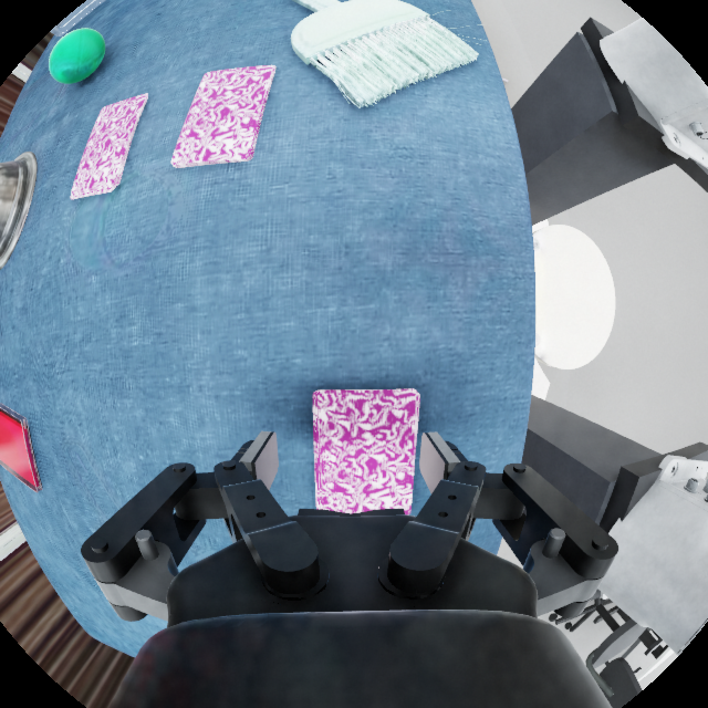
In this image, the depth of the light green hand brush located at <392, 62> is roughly 14.2cm.
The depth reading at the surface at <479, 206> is 16.3cm.
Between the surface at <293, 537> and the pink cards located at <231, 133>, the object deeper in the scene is the pink cards located at <231, 133>.
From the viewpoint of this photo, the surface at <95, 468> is 17.8cm away.
